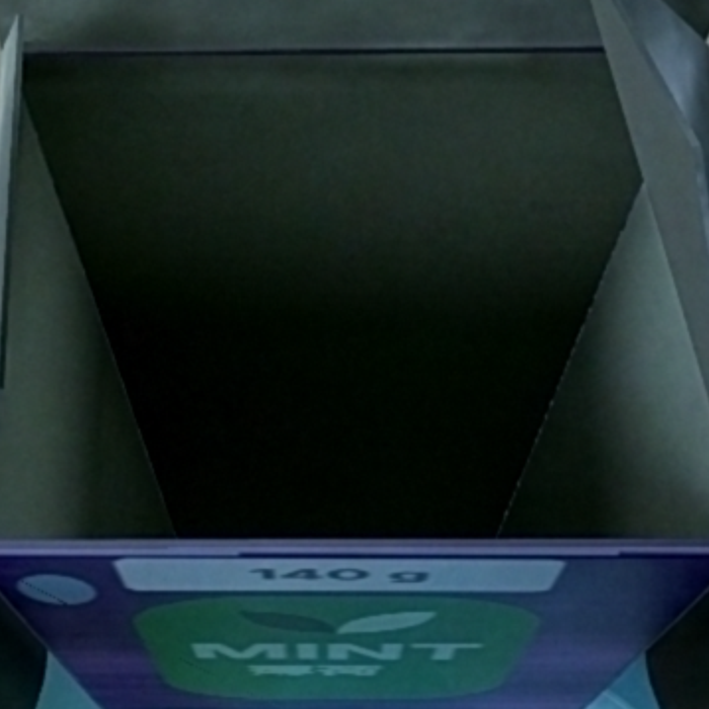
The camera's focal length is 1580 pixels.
the spot at x=471, y=245 depth (from camera): 6.3in.
the spot at x=279, y=565 depth (from camera): 4.5in.
the spot at x=392, y=328 depth (from camera): 7.1in.
the spot at x=228, y=157 depth (from camera): 5.6in.
the spot at x=439, y=368 depth (from camera): 7.6in.
the spot at x=674, y=581 depth (from camera): 4.7in.
the spot at x=320, y=83 observed depth: 5.1in.
